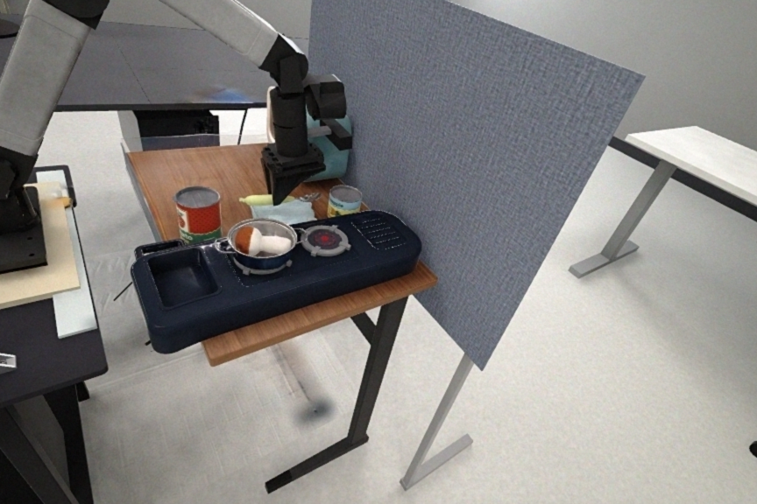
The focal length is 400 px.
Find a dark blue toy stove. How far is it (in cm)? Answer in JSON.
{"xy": [364, 242], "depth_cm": 71.8}
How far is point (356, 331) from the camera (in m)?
1.495
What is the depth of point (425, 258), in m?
0.790
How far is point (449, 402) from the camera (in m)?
0.845
